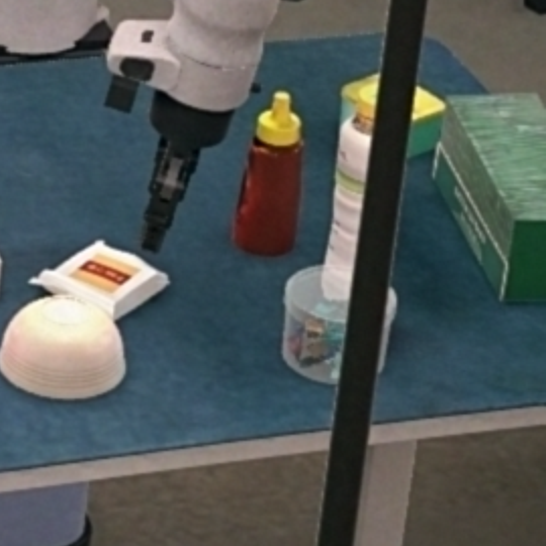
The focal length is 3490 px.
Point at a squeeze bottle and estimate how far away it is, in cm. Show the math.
Pixel: (278, 225)
Edge pixels: (238, 191), (301, 200)
Span in the image = sqrt((301 - 238)^2 + (200 - 191)^2) = 64 px
Actual span: about 6.1 cm
Depth = focal length * actual span / span in the image = 3490 * 6.1 / 64 = 332.6 cm
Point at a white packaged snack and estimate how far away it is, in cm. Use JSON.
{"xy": [118, 296], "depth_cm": 326.4}
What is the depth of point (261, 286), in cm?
333.6
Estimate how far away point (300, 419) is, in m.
3.139
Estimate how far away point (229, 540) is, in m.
4.194
